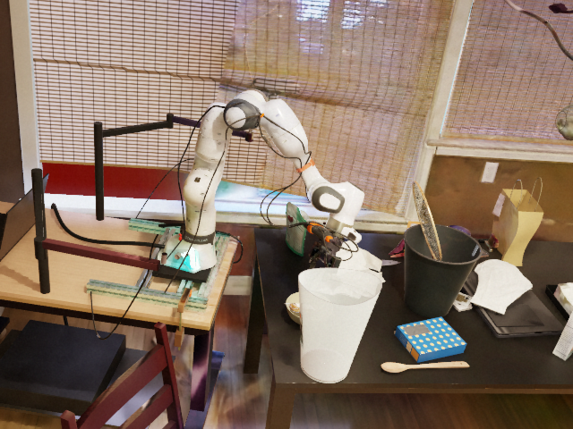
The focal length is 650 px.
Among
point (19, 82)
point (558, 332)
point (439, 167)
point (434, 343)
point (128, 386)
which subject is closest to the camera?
point (128, 386)

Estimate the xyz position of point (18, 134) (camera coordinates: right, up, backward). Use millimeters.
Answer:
(-1267, 379, -3090)

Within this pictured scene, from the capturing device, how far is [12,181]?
10.504 feet

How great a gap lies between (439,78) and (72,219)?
1.829m

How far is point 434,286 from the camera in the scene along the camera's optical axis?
7.542 feet

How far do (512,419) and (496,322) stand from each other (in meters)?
0.936

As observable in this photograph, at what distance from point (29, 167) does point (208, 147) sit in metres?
1.368

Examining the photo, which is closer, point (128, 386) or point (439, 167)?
point (128, 386)

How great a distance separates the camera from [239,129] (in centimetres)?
209.6

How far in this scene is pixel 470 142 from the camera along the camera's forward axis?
132.14 inches

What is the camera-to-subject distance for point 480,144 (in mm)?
3349

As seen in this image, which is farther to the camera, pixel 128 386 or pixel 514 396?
pixel 514 396

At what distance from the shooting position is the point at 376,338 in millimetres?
2254

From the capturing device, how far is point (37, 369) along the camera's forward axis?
2.719 meters

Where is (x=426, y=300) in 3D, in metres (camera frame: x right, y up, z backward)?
(0.503, -0.310, -2.348)

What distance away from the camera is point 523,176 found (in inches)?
138.53

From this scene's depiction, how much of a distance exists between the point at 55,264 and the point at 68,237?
0.202 m

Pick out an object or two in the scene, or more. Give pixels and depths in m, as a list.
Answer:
- white translucent tall bin [336,307]: 1.871 m
- brown paper bag [508,227]: 2.761 m
- black bin [425,290]: 2.322 m
- blue box [415,339]: 2.211 m
- black laptop [541,310]: 2.477 m
- white cloth [500,283]: 2.520 m
